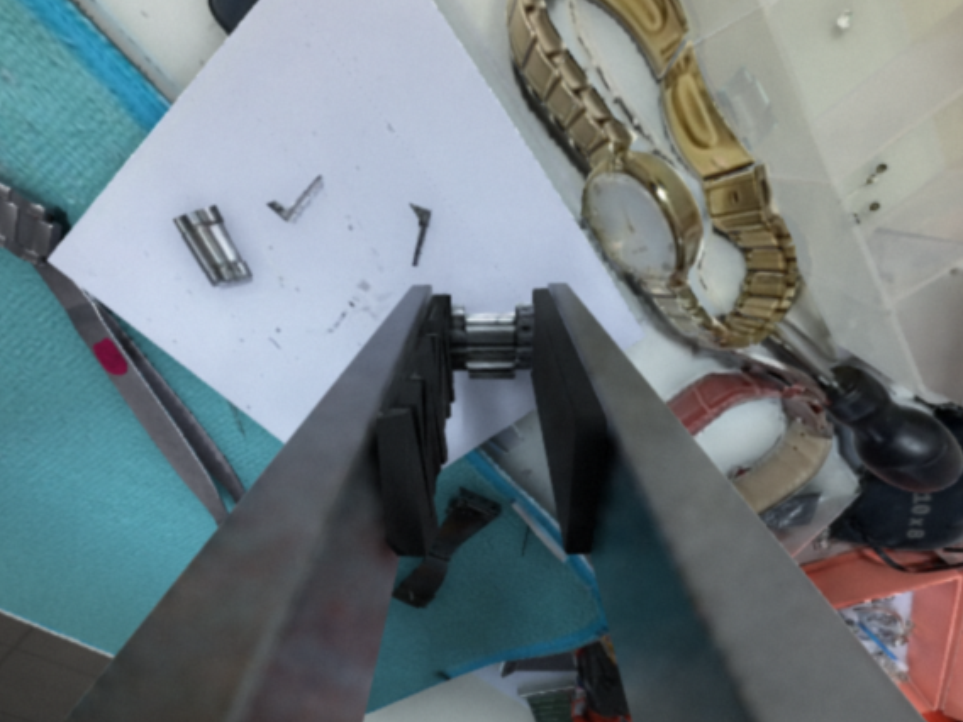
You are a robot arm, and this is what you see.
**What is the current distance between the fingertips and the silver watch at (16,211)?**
~0.128 m

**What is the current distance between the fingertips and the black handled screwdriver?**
~0.145 m

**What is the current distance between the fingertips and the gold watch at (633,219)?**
~0.050 m

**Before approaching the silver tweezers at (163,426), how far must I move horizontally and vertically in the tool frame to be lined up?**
left: 0.105 m / down: 0.044 m

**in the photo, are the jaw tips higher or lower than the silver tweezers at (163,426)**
higher

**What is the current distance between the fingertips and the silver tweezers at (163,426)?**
~0.120 m

